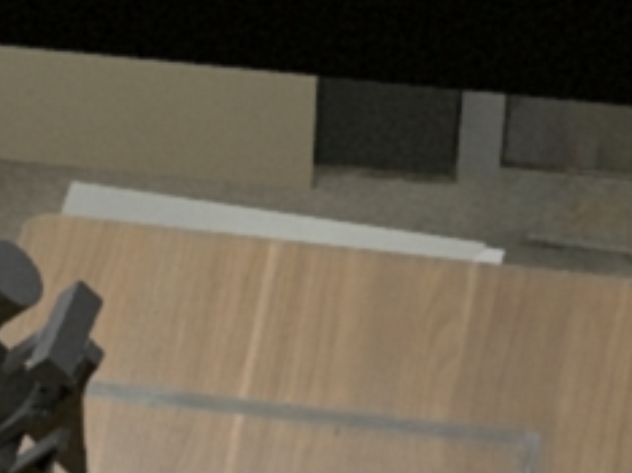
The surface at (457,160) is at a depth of five hundred twenty-two centimetres.
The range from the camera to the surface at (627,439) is three hundred sixty-two centimetres.
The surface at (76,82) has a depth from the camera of five hundred thirteen centimetres.
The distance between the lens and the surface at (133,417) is three hundred sixty-two centimetres.
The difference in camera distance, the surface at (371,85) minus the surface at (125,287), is one hundred thirty-eight centimetres.
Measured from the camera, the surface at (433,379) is three hundred sixty-seven centimetres away.
